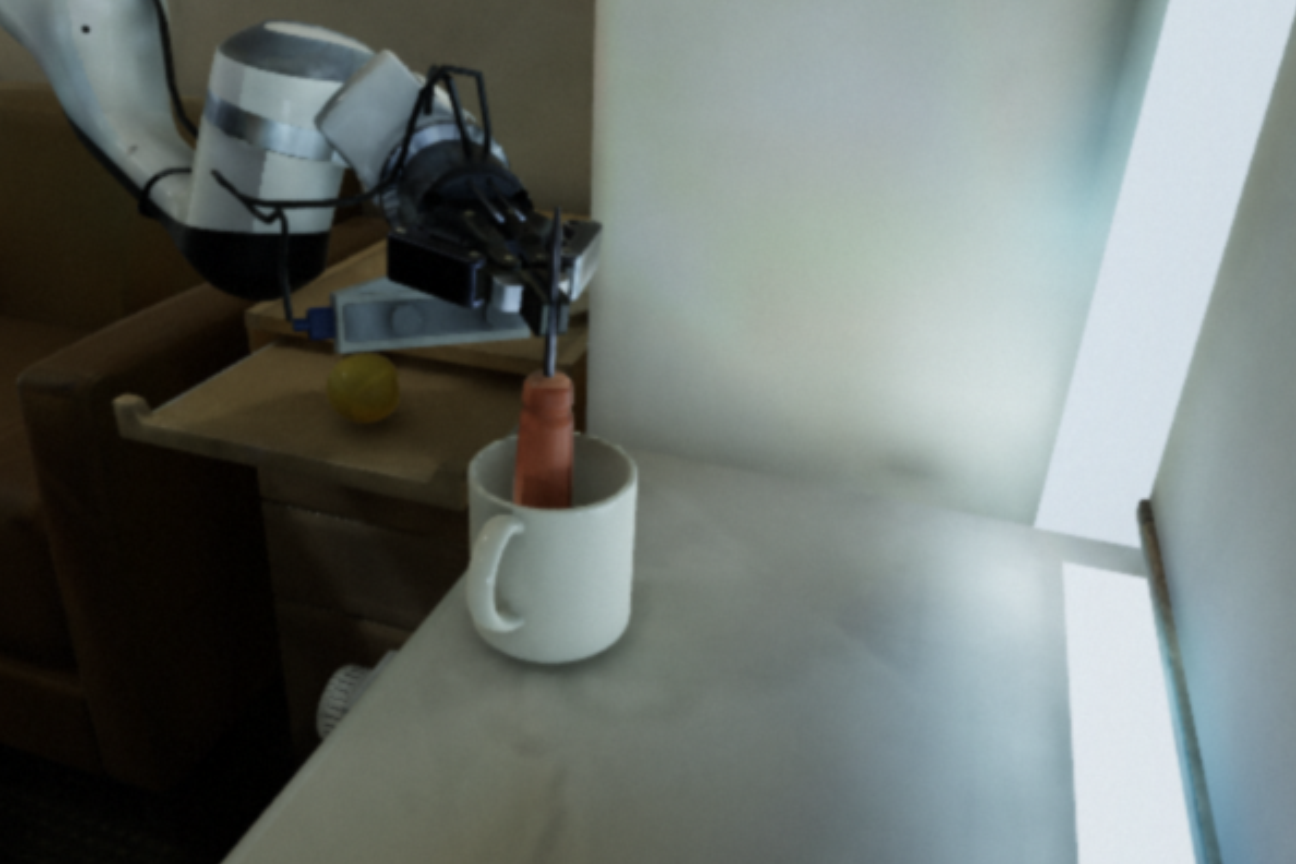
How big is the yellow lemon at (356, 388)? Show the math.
Real size ≈ 6.7 cm
Edge pixels: (327, 388), (399, 388)
Size in pixels = 399 - 327 = 72 px
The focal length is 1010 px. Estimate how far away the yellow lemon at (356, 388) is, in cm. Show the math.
Distance = focal length · real size / size in pixels = 1010 · 6.7 / 72 = 94.0 cm
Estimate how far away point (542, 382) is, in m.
0.514
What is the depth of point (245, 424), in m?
0.981
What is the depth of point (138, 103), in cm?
75.4
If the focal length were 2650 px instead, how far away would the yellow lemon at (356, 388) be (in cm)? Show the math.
Distance = focal length · real size / size in pixels = 2650 · 6.7 / 72 = 246.6 cm
